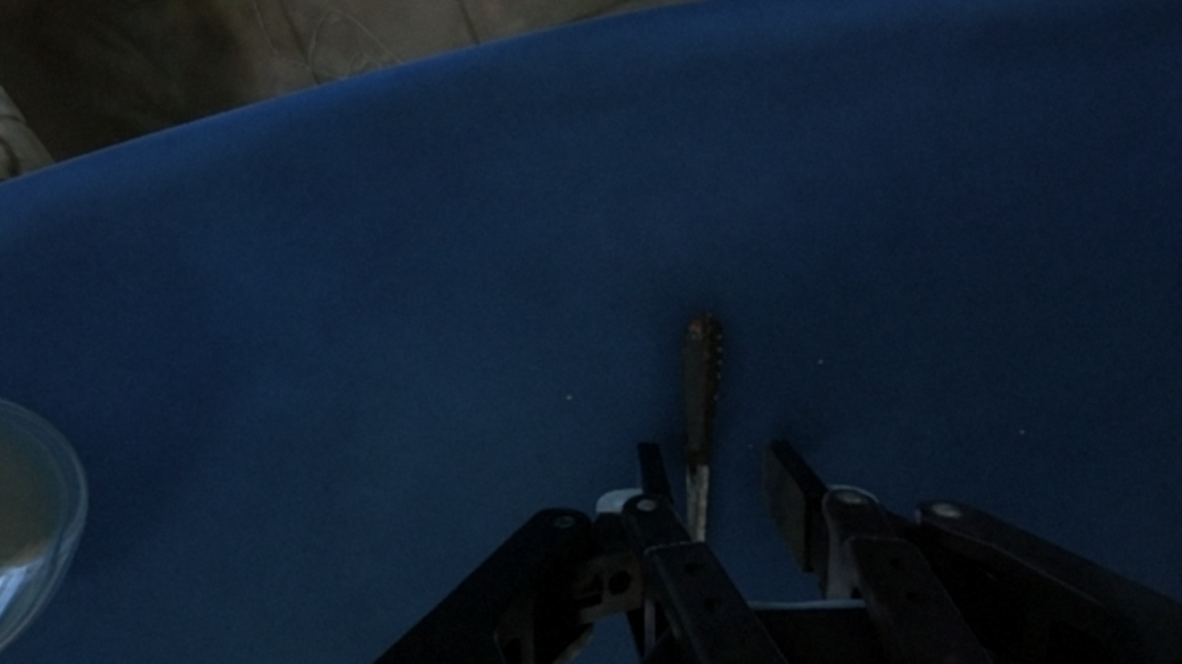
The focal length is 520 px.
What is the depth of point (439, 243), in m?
0.163
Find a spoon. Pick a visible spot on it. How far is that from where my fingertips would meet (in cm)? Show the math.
Where the fingertips would meet: pixel (713, 472), depth ≈ 16.5 cm
Spoon: pixel (700, 343), depth ≈ 16.8 cm
Ahead = object depth − fingertip depth = 16.8 − 16.5 = 0.3 cm
Right of the fingertips ≈ -0.3 cm
Down from the fingertips ≈ -4.0 cm
Total distance = √(ahead² + right² + down²) = √(0.3² + (-0.3)² + (-4.0)²) = 4.0 cm
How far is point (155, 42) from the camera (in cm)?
97.7
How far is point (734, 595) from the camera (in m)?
0.082
